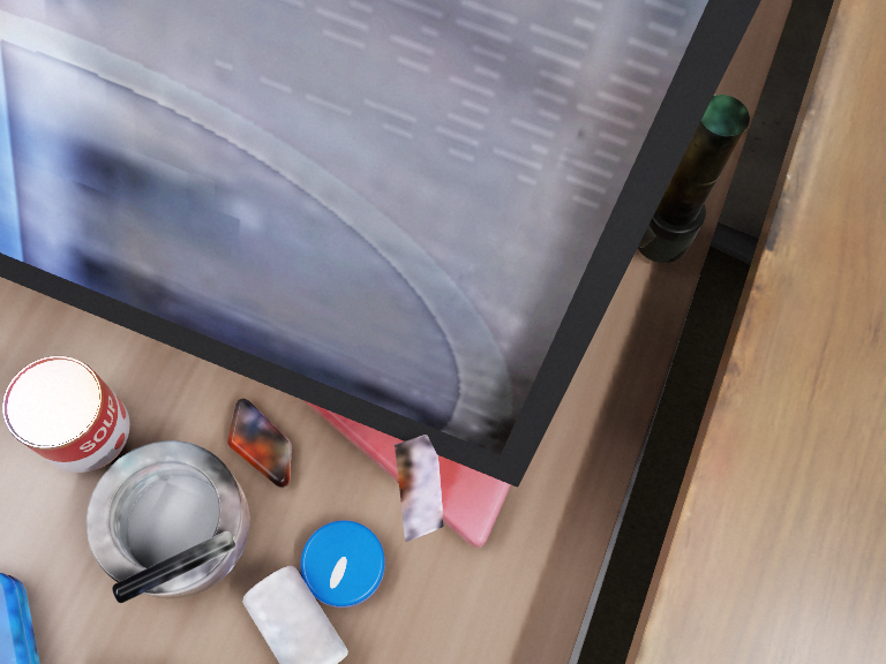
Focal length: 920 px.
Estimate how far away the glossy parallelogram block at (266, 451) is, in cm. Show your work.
Real size ≈ 6.6 cm
Opposite edges: (231, 416), (290, 474)
Size in pixels = √((290 − 231)² + (474 − 416)²) = 83 px
Distance = focal length × real size ÷ size in pixels = 920 × 6.6 ÷ 83 = 73.2 cm
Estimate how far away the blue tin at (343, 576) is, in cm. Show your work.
Real size ≈ 6.3 cm
Opposite edges: (343, 520), (343, 607)
Size in pixels = 607 − 520 = 87 px
Distance = focal length × real size ÷ size in pixels = 920 × 6.3 ÷ 87 = 66.6 cm
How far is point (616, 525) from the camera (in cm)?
71.8
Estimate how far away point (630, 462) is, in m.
0.73
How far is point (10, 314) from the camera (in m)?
0.75
